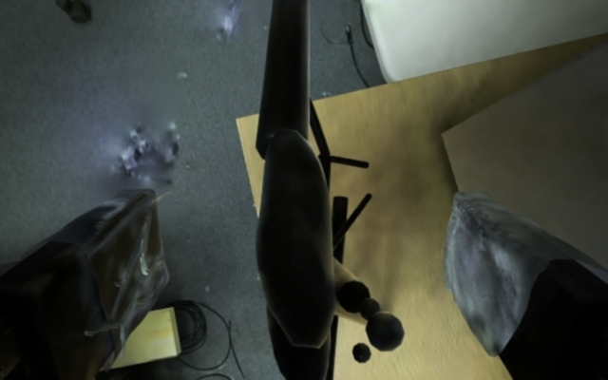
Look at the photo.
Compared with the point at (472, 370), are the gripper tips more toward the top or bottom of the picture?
Top
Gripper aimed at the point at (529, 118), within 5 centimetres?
No
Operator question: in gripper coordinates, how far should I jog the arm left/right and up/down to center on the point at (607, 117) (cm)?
Right by 10.6 centimetres, up by 2.0 centimetres
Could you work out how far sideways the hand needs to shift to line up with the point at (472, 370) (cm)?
Right by 14.0 centimetres
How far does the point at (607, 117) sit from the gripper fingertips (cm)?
11.6 centimetres
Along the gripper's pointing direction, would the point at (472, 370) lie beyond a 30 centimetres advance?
No
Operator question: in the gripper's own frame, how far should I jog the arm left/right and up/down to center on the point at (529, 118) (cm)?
Right by 10.3 centimetres, up by 1.4 centimetres
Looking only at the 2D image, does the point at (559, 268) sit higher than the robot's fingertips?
No
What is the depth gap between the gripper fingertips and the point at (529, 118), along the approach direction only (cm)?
8.4 centimetres
